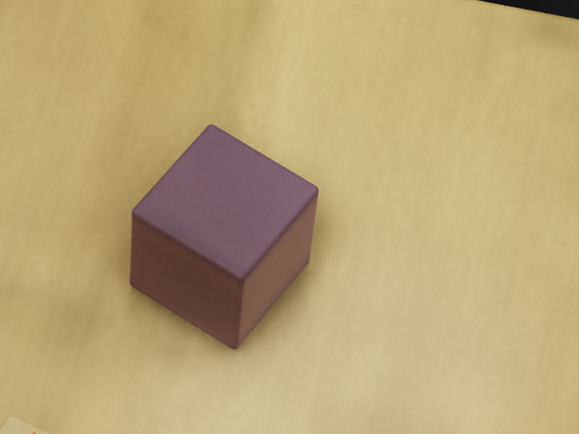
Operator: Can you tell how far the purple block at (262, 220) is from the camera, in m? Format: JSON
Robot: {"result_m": 0.503}
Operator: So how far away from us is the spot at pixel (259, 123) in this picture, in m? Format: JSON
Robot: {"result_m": 0.548}
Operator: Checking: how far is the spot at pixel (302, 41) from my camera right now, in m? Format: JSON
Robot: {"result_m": 0.561}
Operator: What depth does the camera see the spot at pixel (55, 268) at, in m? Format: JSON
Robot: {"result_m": 0.526}
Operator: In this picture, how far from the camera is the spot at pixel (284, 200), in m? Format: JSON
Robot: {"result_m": 0.506}
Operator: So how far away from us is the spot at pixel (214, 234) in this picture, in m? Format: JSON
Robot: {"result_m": 0.501}
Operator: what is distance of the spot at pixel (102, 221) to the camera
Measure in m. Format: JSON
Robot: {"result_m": 0.533}
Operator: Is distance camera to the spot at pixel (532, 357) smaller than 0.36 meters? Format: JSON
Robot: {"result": false}
